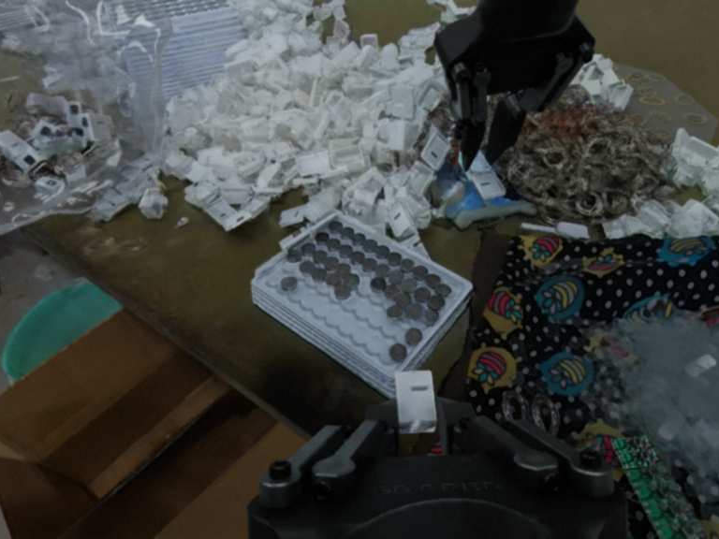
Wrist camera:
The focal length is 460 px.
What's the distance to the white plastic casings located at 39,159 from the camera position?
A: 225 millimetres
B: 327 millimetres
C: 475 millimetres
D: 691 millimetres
C: 475 millimetres
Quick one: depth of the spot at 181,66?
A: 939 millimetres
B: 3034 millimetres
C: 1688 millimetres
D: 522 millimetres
D: 522 millimetres
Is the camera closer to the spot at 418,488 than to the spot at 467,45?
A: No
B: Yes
B: Yes
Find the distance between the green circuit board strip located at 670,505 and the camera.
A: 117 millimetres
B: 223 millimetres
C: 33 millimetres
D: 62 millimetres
B: 223 millimetres
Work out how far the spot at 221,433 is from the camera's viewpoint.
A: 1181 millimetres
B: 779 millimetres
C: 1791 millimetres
B: 779 millimetres
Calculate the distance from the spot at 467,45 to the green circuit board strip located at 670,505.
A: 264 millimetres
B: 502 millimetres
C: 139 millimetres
A: 264 millimetres
